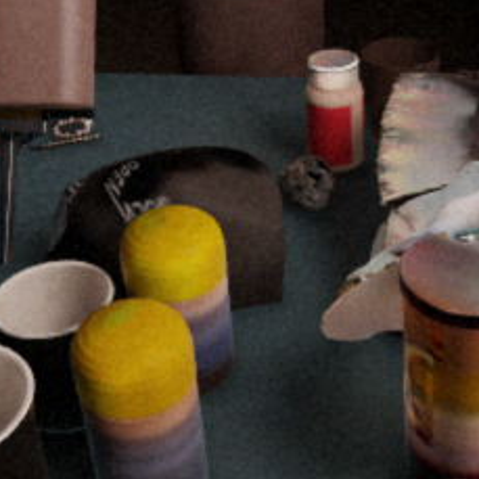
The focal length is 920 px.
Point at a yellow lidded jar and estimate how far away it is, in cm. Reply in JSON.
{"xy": [149, 457], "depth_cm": 45.1}
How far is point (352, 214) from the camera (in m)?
0.716
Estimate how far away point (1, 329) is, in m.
0.502
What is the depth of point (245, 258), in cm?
60.0
